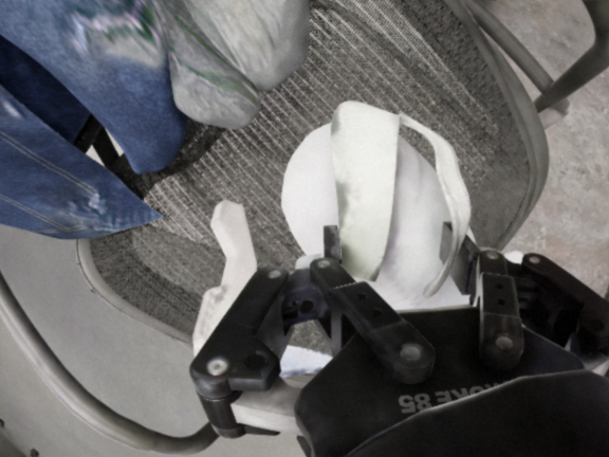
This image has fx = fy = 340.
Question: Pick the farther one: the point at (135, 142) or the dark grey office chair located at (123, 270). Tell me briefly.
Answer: The dark grey office chair located at (123, 270).

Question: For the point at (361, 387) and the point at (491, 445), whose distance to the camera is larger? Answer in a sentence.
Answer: I'd go with the point at (361, 387).

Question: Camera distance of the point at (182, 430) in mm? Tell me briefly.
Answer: About 1157 mm from the camera.

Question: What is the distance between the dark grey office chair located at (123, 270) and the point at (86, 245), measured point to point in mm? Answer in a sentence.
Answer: That's roughly 53 mm.

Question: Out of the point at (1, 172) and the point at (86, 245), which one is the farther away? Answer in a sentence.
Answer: The point at (86, 245) is more distant.

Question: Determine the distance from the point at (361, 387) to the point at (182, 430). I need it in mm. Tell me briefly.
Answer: Just about 1429 mm.

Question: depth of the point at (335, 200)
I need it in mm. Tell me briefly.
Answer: Close to 172 mm.

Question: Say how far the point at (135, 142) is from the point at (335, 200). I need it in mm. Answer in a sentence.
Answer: It comes to 189 mm.

